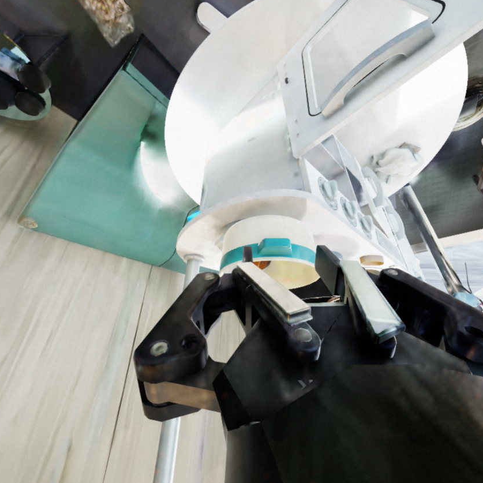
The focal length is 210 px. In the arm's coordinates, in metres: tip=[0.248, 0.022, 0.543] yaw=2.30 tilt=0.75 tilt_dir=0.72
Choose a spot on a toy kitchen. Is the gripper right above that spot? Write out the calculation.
Toy kitchen: at (373, 44)
Going straight down, the gripper lands at: (257, 14)
Error right in the image ≈ 0.149 m
Error up in the image ≈ 0.040 m (measured parallel to the ground, though from here the point appears below the landing spot)
Image right, in the arm's axes = (cos(yaw), sin(yaw)) = (cos(2.30), sin(2.30)) = (-0.666, 0.746)
Image up, in the arm's axes = (-sin(yaw), cos(yaw)) = (-0.746, -0.666)
Move = error right · image right + error up · image up = 0.149 · (-0.666, 0.746) + 0.040 · (-0.746, -0.666) = (-0.129, 0.085) m
Target = tip + move = (0.248, 0.022) + (-0.129, 0.085) = (0.119, 0.107) m
Distance to move = √((-0.129)² + 0.085²) = 0.154 m
Lined up (within 0.02 m)? 0.154 ≥ 0.02, so no
